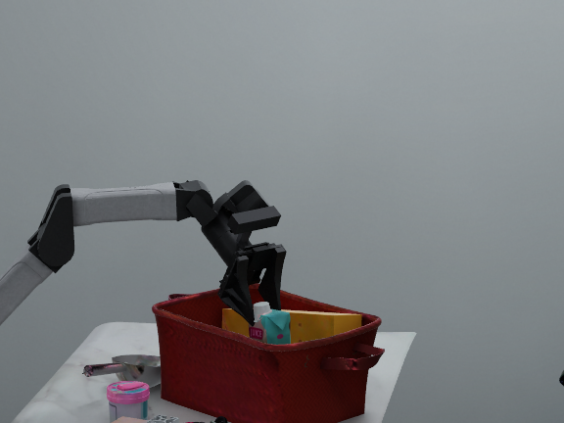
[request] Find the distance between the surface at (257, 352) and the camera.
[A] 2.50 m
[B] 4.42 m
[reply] B
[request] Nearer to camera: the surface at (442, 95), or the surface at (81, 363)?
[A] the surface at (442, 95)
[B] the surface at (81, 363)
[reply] B
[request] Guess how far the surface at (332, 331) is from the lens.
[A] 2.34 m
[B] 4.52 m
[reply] B
